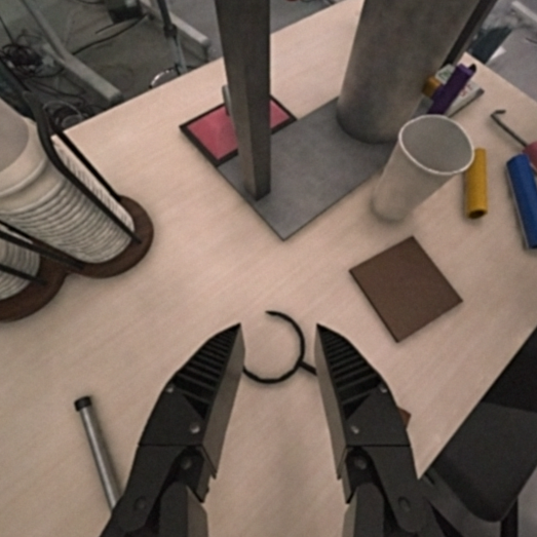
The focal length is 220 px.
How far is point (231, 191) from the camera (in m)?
0.30
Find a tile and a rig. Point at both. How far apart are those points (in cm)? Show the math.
Tile: at (394, 282), depth ≈ 26.9 cm
Rig: at (301, 160), depth ≈ 31.1 cm
Offset across the image ≈ 20.4 cm
Depth offset = 31.1 - 26.9 = 4.2 cm
Total distance = √(offset across the image² + depth offset²) = √(20.4² + 4.2²) = 20.8 cm
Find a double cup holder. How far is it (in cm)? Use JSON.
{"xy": [67, 263], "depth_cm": 22.7}
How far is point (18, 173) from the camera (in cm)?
15.1
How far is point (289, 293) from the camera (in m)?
0.26
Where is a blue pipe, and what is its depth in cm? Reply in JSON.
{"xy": [534, 204], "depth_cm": 29.6}
